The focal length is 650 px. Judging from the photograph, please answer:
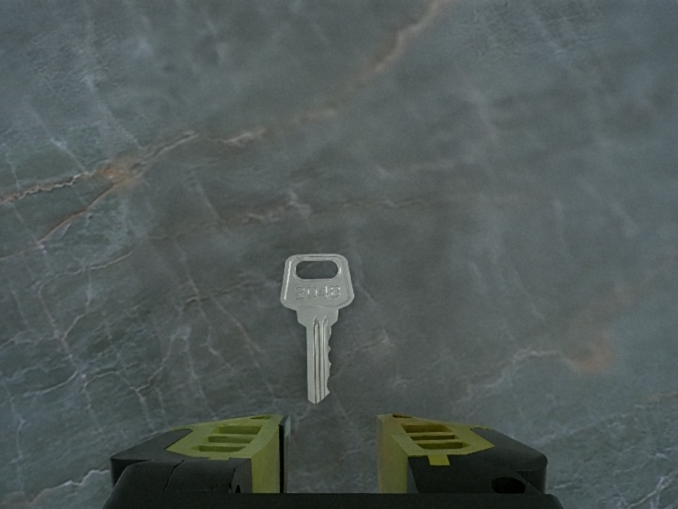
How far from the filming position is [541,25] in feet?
0.764

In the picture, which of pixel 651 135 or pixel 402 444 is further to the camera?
pixel 651 135

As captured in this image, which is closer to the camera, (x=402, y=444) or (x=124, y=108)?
(x=402, y=444)

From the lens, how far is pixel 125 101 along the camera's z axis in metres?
0.213

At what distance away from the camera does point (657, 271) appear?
0.241 m

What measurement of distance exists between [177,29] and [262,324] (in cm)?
10.2

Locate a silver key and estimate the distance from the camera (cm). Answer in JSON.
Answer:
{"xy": [323, 304], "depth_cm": 22.1}

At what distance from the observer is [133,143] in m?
0.214

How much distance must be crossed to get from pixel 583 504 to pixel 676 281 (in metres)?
0.089

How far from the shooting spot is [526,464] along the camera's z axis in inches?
4.59

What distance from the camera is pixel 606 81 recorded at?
237mm

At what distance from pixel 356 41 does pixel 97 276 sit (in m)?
0.118

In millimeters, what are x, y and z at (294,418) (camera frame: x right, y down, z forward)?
(-15, 56, 223)

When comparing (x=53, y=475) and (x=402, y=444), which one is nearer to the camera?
(x=402, y=444)

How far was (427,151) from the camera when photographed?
0.747 ft

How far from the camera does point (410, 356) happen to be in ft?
0.748

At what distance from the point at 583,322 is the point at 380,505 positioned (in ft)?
0.540

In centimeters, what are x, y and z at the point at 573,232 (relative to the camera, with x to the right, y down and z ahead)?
(8.5, -0.8, 23.6)
